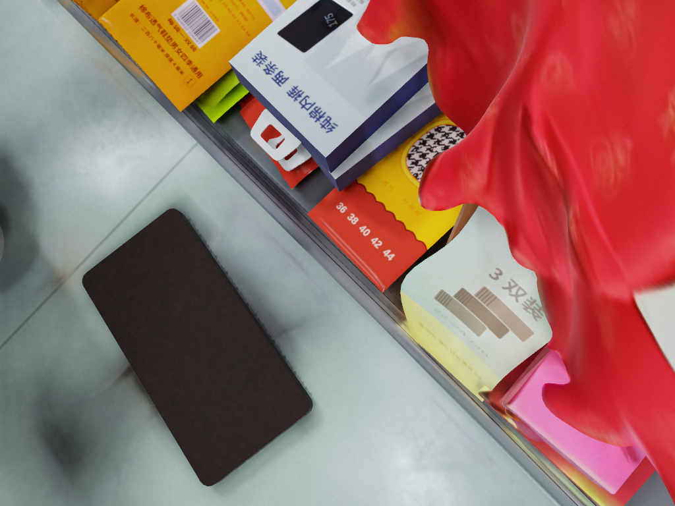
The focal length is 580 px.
Could you estimate how far the blue white box near column 354, row 166 is from the camera, in inches?

Somewhere near 18.7 inches.

Could you estimate how far the surface at column 168, row 450 is from the camera, in inches?

Somewhere near 26.2 inches.

Could you estimate how far the surface at column 600, row 447 is from the camera, in inches?

Somewhere near 14.6 inches.

Could you estimate how far the surface at column 8, row 12 is from the camera, in inches?

Somewhere near 33.2 inches.

Could you estimate how far the surface at column 215, row 349 is from the camera, in inches?

Somewhere near 26.1 inches.

Could you estimate how far the surface at column 55, row 343 is from the camera, in inches?

Somewhere near 28.3 inches.

